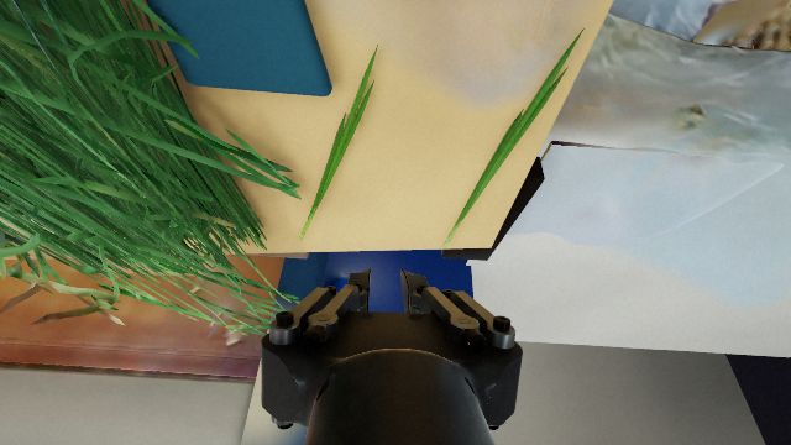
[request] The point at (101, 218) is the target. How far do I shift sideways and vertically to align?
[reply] left by 0.210 m / up by 0.035 m
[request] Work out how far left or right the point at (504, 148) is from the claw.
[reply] right by 0.085 m
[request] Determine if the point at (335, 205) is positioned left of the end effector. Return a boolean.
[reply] true
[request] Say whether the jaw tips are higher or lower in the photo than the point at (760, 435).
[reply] higher
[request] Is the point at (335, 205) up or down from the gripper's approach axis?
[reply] up
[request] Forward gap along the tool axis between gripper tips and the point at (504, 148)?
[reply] ~0.013 m
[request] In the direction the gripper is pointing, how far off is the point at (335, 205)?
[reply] ~0.090 m
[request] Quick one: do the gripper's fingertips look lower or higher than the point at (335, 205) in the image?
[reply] lower
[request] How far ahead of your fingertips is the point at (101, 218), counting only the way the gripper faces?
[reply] ~0.032 m
